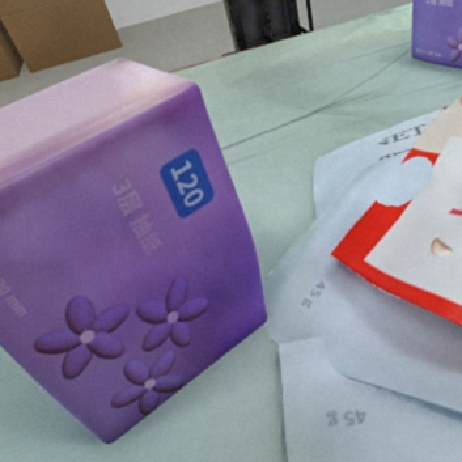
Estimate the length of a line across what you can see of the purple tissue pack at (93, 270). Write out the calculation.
Physical span ≈ 14.0 cm
Edges: (20, 99), (153, 410)
Span in pixels = √((153 − 20)² + (410 − 99)²) = 338 px
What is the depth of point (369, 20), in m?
0.589
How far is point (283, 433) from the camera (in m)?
0.190
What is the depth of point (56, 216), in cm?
14.0
